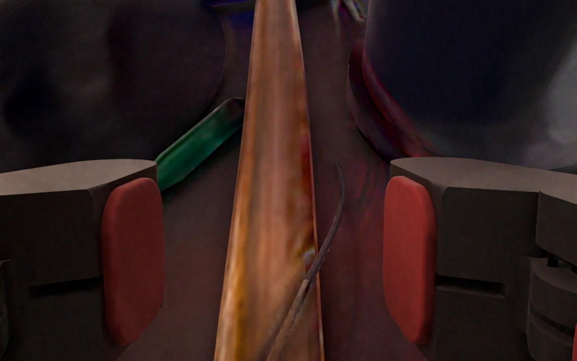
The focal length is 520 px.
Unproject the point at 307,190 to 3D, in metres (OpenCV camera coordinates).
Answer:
(0.007, 0.004, 0.181)

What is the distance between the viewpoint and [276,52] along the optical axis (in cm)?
21.5

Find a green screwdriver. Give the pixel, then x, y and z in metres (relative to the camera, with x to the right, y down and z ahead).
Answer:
[210,126], at (-0.032, -0.022, 0.214)

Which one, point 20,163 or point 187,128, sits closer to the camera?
point 20,163

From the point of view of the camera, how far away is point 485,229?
0.312 feet

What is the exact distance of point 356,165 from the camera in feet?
0.714

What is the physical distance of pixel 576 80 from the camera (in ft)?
0.526

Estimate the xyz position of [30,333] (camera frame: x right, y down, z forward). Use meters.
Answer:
(-0.048, 0.029, 0.097)

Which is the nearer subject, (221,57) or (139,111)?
(139,111)

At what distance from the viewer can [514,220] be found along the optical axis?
9.3 cm

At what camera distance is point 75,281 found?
106mm

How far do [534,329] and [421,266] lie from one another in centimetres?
2.4

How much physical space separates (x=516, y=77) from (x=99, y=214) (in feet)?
0.430

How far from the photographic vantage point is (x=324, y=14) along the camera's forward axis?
0.280 m

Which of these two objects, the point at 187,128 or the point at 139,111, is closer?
the point at 139,111

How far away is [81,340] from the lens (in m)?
0.101

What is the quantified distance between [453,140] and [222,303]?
10.3 cm

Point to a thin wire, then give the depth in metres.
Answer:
(335, 223), 0.174 metres

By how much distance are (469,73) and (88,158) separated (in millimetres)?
138
